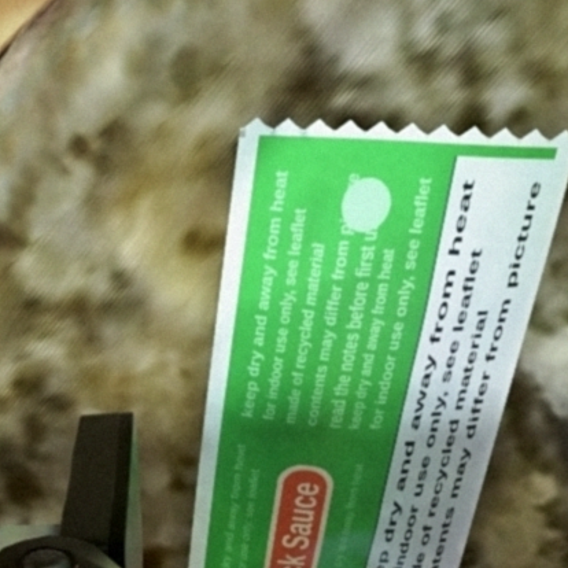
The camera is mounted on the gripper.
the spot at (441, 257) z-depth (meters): 0.166
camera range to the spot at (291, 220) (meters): 0.163
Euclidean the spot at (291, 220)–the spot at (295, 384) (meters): 0.025
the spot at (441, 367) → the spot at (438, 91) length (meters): 0.039
